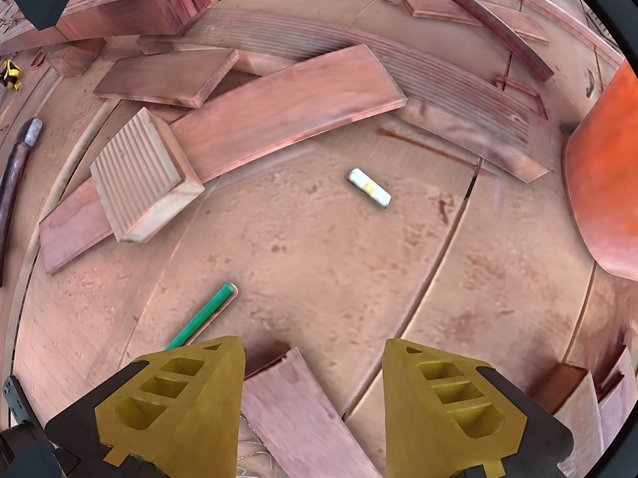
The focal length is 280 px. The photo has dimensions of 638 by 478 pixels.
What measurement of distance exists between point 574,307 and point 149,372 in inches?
13.81

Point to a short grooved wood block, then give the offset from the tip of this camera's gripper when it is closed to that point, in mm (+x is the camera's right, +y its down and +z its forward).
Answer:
[142,168], offset (-119, -86, 68)

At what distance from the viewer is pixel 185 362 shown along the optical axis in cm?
6.9

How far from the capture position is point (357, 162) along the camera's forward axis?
8.93 inches

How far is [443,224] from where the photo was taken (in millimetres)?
217

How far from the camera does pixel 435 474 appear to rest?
3.5 centimetres

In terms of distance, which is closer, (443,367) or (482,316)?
(443,367)

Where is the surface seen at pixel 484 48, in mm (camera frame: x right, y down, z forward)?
(212, -243, 252)

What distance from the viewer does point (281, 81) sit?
192 mm

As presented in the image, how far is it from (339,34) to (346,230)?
18.3 cm

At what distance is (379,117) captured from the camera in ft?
0.766

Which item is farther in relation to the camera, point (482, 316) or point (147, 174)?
point (482, 316)

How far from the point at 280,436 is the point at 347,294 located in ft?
0.418

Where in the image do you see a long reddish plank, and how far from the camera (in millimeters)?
(258, 114), 192 millimeters

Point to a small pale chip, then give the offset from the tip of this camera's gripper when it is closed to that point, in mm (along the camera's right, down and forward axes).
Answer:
(374, 194), offset (46, -73, 125)

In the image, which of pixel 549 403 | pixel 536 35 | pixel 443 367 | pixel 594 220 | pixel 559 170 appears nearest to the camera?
pixel 443 367

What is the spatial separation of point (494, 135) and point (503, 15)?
29.7 cm

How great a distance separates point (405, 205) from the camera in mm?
220

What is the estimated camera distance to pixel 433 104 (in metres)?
0.195

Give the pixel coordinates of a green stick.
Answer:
(192,328)

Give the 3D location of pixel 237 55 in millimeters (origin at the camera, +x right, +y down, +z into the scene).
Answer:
(-74, -165, 204)
